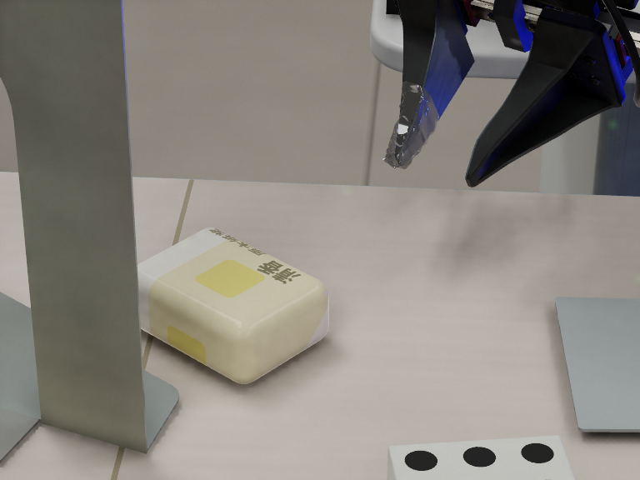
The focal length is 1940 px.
[request] Distance of the spot at x=551, y=136 from the lens? Tell me briefly.
[reply] About 80.9 cm from the camera.
[request] Of the spot at x=102, y=264 and the spot at x=447, y=123, which lies nearer to the camera? Tell me briefly.
[reply] It's the spot at x=102, y=264.
[request] Tell me the distance from the viewpoint to the spot at x=497, y=247. Tell me briefly.
[reply] Approximately 83.5 cm.
[request] Depth to the spot at x=215, y=48, please. Tell me briefly.
[reply] Looks like 270.1 cm.
[request] Guess how far the spot at x=239, y=246 is from the lens. Tell me briefly.
[reply] The spot at x=239, y=246 sits about 78.1 cm away.
